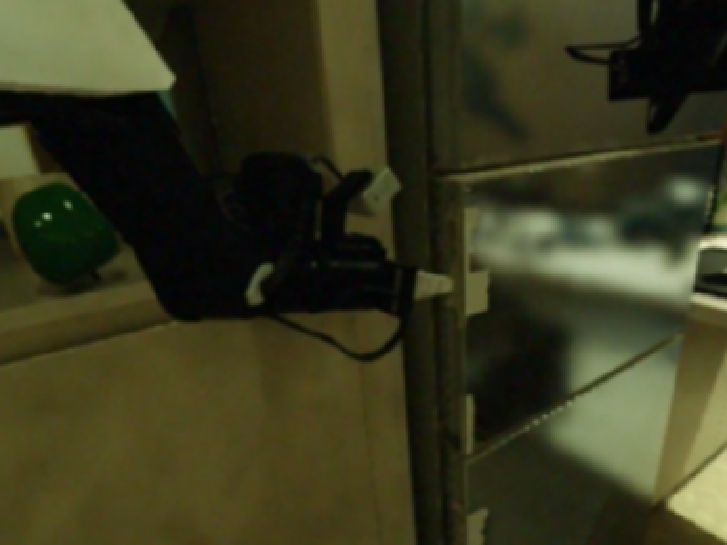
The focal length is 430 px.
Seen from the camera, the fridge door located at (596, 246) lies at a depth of 60.1 cm.
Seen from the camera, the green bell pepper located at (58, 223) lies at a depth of 37.9 cm.
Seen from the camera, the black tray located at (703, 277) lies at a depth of 94.3 cm.
